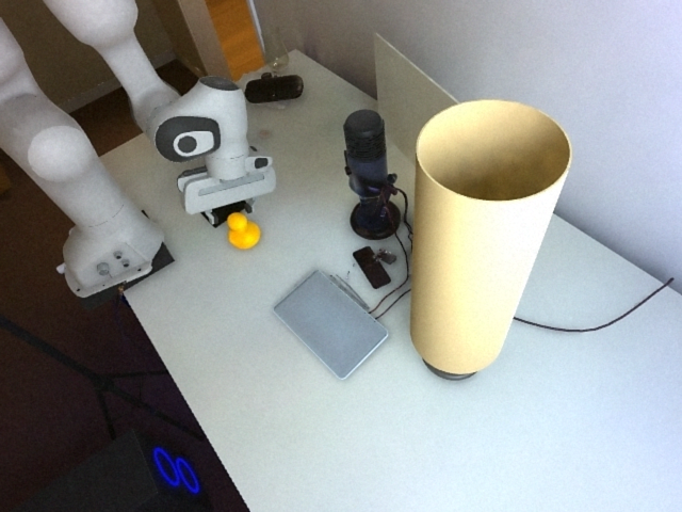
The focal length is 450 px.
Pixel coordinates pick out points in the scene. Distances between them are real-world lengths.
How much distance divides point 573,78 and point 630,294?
0.405 m

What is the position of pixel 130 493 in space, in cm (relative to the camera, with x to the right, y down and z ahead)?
(-50.6, 57.1, 108.1)

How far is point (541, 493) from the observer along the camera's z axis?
0.667m

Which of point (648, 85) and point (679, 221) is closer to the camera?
point (648, 85)

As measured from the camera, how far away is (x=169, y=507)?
3.835 feet

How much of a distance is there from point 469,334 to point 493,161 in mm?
220

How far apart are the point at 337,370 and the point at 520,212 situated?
510 millimetres

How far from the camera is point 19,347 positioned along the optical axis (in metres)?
1.808

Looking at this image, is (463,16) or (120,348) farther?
(120,348)

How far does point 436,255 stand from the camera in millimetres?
477

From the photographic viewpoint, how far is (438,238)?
1.484 ft

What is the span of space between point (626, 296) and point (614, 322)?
0.067m

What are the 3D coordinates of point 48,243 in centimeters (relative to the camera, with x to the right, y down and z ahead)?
(-137.8, -5.8, 211.6)

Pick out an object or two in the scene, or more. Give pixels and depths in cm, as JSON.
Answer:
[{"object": "yellow rubber duck", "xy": [244, 234], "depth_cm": 98.7}, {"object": "desk lamp", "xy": [484, 202], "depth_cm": 38.0}, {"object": "dark oblong case", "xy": [280, 84], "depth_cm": 125.3}, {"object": "clear glass container", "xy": [276, 44], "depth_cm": 129.9}, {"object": "microphone", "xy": [367, 141], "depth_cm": 75.8}]

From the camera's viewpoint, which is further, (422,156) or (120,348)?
(120,348)

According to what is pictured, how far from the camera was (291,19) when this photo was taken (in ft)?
4.813

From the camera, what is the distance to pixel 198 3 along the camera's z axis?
229.0 centimetres

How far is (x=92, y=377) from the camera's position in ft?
3.933
